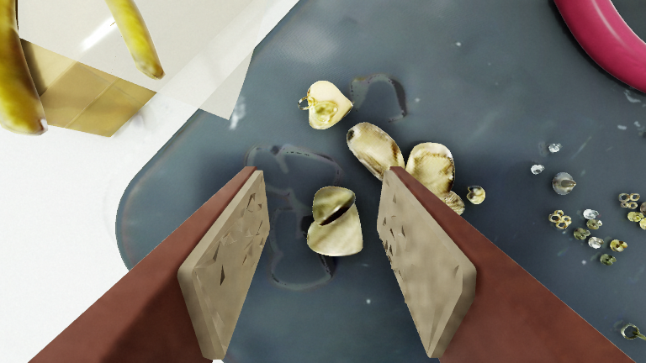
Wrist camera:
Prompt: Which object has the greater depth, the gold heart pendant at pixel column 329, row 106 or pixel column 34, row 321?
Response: pixel column 34, row 321

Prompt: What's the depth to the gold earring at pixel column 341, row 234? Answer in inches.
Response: 3.5

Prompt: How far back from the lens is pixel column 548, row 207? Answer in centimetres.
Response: 9.4

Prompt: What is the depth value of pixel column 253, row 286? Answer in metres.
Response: 0.093

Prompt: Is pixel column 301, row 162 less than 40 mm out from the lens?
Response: no

